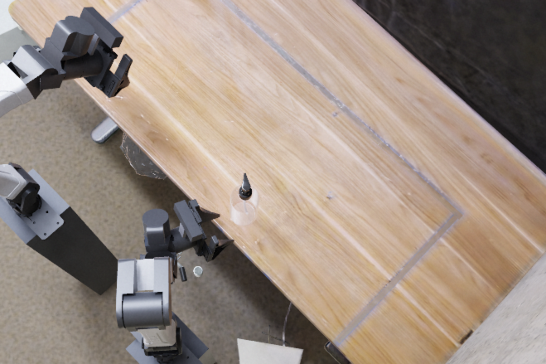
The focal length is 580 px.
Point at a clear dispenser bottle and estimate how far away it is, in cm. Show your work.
Pixel: (244, 210)
Edge pixels: (229, 204), (258, 206)
Apparent size = √((258 - 229)² + (206 - 204)²) = 29 px
Physical size ≈ 6.7 cm
Depth = focal length · physical size / apparent size = 580 · 6.7 / 29 = 134.0 cm
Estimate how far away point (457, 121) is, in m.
1.585
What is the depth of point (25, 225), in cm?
143.6
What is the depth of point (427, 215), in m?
1.513
